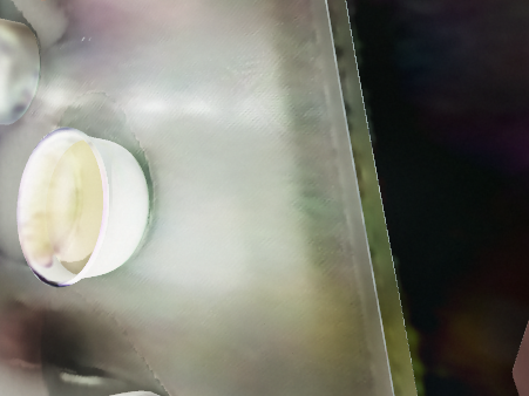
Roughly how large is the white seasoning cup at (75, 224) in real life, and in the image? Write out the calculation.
Physical span: about 11.0 cm
Endpoints: (55, 286), (104, 139)
Span in pixels = sqrt((104 - 55)^2 + (286 - 139)^2) = 155 px
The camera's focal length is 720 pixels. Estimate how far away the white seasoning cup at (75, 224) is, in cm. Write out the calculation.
Depth = focal length * physical span / span in pixels = 720 * 11.0 / 155 = 51.1 cm
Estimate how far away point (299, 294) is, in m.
0.44
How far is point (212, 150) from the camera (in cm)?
50.3
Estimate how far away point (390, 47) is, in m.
0.40
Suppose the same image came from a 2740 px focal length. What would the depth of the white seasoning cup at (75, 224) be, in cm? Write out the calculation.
Depth = focal length * physical span / span in pixels = 2740 * 11.0 / 155 = 194.5 cm
